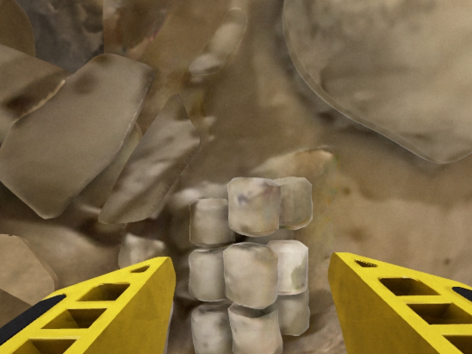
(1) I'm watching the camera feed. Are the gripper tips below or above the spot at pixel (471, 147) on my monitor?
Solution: below
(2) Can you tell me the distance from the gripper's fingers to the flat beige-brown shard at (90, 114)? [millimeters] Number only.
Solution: 172
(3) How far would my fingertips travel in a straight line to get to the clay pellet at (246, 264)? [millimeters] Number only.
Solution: 90
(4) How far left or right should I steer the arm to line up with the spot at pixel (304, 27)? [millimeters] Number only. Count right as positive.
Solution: 47
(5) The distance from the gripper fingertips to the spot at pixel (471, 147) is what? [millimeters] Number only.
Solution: 266
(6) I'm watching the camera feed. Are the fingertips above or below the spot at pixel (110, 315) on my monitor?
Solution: above
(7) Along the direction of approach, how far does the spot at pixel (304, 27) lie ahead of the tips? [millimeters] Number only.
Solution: 182
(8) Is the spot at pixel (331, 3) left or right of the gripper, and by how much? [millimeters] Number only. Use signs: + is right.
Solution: 57
